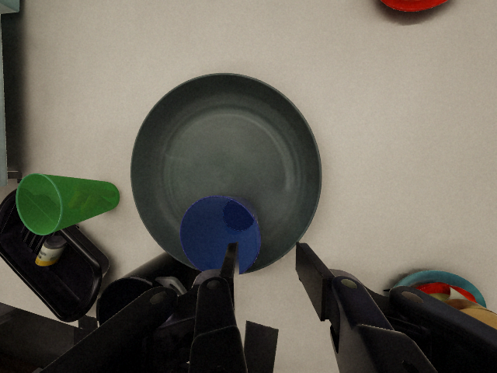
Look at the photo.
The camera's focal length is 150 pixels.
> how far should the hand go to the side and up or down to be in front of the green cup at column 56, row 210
0.300 m to the left and 0.003 m up
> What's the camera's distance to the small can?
about 0.269 m
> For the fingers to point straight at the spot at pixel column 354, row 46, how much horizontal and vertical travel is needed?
0.115 m to the right and 0.211 m up
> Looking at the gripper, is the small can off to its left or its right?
left
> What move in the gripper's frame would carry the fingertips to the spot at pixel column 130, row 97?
0.204 m to the left, 0.181 m up and 0.150 m forward
